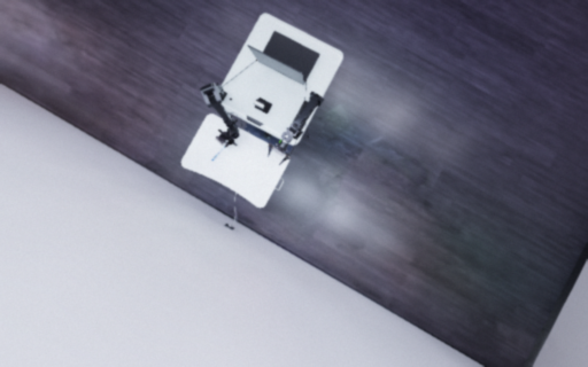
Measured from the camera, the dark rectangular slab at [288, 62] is 1.60 m away.
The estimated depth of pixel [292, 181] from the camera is 2.32 m.
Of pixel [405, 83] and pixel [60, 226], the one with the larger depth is pixel [405, 83].
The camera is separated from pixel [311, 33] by 2.38 m.
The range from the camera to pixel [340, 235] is 2.30 m.
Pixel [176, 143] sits 2.33 m from the camera.
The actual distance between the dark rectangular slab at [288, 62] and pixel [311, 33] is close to 1.11 m.
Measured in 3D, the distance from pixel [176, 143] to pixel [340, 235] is 1.99 m.
